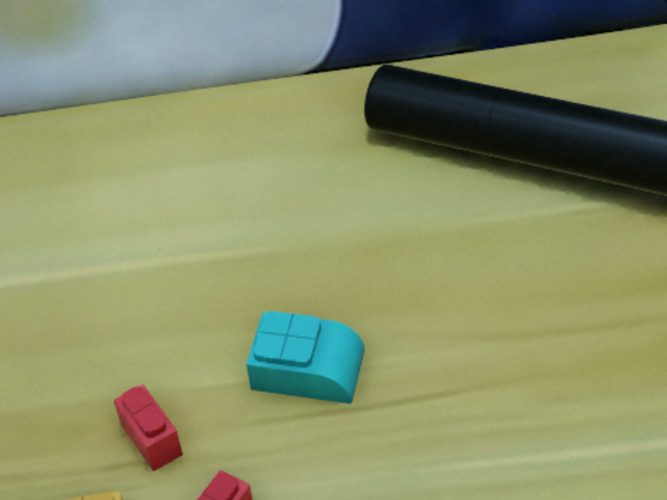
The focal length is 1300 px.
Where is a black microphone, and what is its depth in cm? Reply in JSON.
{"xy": [407, 97], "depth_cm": 66.8}
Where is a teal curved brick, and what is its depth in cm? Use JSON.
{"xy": [321, 364], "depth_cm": 58.0}
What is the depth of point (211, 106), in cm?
73.2
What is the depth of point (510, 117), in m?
0.645
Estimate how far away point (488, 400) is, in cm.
57.8
